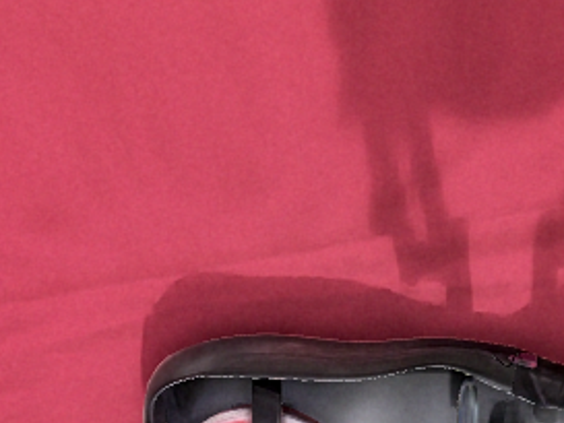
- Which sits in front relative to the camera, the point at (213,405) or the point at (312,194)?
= point at (312,194)
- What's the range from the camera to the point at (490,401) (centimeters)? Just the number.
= 16.8
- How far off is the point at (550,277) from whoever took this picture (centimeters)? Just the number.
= 15.3
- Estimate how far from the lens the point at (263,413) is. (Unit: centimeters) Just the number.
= 17.4
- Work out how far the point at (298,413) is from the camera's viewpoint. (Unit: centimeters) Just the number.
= 17.6
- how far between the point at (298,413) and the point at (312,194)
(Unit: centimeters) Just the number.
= 7.9
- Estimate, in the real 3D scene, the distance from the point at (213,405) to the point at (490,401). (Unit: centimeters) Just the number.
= 9.8
